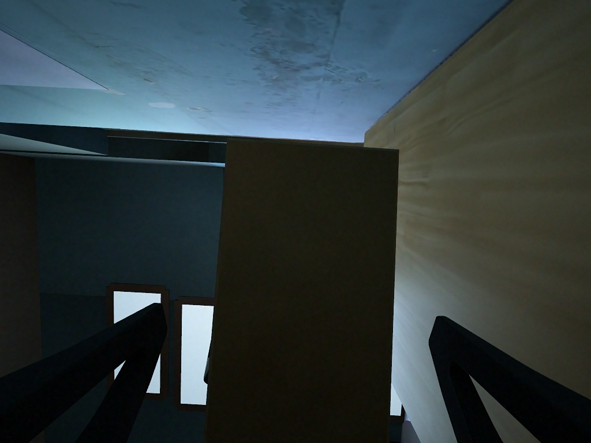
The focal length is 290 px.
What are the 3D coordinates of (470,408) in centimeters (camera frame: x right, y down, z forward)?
(5.2, 5.6, 8.6)

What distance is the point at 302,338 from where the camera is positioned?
13.4cm

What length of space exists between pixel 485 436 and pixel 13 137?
5.540 ft

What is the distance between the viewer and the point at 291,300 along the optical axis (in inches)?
5.32

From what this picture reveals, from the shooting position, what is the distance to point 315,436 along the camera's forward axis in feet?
0.430

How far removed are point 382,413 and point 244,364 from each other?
0.219ft

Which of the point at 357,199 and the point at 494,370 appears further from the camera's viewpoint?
the point at 357,199

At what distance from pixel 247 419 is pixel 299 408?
24 millimetres

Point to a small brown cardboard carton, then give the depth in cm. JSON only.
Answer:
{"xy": [325, 222], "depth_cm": 13.8}

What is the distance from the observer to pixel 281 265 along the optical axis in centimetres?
13.6

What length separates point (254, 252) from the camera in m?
0.136

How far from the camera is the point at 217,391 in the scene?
0.131 m

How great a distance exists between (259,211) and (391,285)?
7.2cm

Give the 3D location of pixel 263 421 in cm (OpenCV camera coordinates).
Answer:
(-1.4, 9.0, 13.1)

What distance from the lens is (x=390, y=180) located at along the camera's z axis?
141 millimetres

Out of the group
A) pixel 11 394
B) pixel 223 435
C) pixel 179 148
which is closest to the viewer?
pixel 11 394

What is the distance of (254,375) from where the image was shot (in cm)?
13.2
